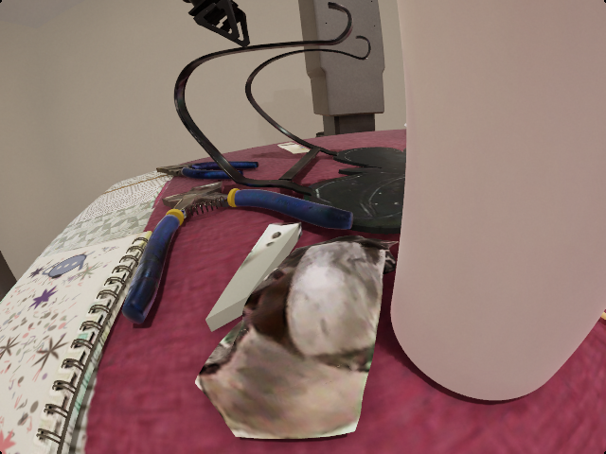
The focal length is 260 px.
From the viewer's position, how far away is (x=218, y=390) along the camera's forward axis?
0.070 meters

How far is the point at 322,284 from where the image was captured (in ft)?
0.309

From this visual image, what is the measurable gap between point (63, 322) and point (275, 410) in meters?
0.131

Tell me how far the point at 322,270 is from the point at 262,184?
0.511ft

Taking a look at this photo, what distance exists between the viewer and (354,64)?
56.3 cm

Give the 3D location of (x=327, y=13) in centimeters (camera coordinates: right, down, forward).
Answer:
(5.9, -52.6, 48.6)

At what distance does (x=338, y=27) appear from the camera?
51.0cm

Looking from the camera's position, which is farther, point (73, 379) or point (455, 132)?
point (73, 379)

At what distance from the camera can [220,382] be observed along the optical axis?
72mm

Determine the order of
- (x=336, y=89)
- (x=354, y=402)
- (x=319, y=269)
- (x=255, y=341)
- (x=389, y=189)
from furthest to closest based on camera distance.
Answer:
(x=336, y=89), (x=389, y=189), (x=319, y=269), (x=255, y=341), (x=354, y=402)

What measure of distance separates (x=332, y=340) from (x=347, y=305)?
0.53 inches

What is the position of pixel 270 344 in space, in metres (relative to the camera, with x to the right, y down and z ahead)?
(-0.011, 0.039, 0.080)

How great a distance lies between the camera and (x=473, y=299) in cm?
5.2

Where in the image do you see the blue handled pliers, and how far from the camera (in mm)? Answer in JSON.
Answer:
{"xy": [181, 203], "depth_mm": 229}

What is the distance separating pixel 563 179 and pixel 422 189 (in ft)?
0.121

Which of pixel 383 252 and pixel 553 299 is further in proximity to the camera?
pixel 383 252

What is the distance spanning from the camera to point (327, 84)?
1.900 ft

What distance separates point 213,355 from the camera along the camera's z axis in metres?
0.081
